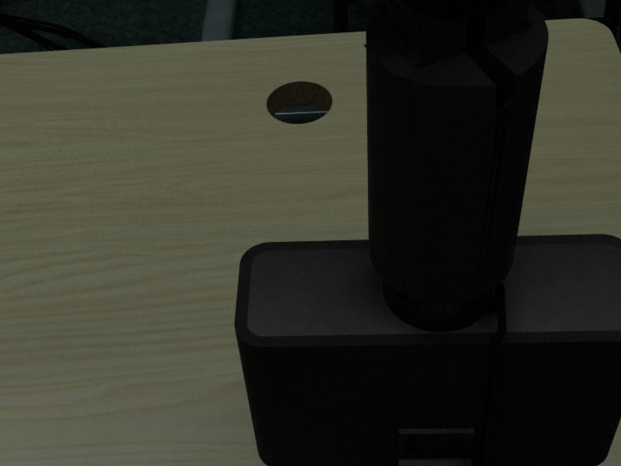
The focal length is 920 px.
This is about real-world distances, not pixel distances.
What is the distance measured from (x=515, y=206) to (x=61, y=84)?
549 millimetres

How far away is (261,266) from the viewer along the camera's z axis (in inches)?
12.88

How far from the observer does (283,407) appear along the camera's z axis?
330mm

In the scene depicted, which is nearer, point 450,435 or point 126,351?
point 450,435

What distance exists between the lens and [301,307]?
1.030ft

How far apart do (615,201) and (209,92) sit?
0.312m

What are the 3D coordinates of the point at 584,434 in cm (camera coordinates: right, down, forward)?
(10.0, 7.3, 33.9)

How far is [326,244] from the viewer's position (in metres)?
0.333

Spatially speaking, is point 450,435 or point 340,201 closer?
point 450,435

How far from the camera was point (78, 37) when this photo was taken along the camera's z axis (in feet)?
6.211

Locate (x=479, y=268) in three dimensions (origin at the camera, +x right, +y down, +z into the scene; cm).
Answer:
(5.0, 1.0, 27.6)

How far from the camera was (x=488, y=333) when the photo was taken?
0.302m

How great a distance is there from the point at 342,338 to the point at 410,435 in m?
0.058

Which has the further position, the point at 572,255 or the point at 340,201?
the point at 340,201

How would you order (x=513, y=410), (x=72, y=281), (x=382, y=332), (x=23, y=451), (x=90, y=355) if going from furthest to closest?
(x=72, y=281), (x=90, y=355), (x=23, y=451), (x=513, y=410), (x=382, y=332)

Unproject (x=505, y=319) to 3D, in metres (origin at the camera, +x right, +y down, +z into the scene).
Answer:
(0.063, 0.028, 0.297)

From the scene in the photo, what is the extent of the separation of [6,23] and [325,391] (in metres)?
1.831

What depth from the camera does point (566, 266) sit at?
0.320m

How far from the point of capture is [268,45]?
75.8cm

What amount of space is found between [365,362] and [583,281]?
79 mm

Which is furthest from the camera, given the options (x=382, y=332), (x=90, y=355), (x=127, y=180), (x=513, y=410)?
(x=127, y=180)

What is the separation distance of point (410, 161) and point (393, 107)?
1.7cm

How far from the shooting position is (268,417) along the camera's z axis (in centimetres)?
33.5
